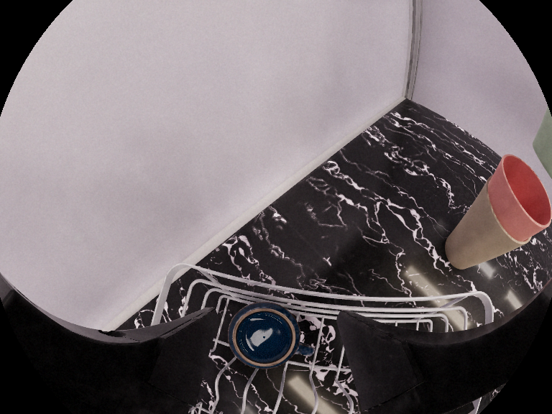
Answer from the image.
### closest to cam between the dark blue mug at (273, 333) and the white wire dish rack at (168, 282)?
the dark blue mug

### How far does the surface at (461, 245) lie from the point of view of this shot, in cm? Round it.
roughly 17 cm

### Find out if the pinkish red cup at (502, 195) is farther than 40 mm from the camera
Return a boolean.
true

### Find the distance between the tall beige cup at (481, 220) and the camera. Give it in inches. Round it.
roughly 5 in

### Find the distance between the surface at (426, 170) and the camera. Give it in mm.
roughly 297 mm

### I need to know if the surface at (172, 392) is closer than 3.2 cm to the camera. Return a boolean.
false

